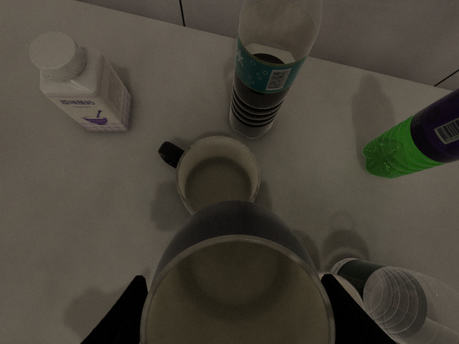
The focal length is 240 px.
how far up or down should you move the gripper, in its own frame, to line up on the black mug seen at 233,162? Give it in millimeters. Move the gripper 11 mm down.
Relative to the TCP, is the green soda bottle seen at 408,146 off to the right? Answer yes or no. yes
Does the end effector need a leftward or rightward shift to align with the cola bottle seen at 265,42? Right!
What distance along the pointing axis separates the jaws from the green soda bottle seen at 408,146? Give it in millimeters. Roughly 150 mm ahead of the tips.
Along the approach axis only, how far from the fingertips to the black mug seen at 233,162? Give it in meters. Estimated 0.206 m.
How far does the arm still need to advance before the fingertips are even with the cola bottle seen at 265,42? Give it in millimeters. 100 mm ahead.
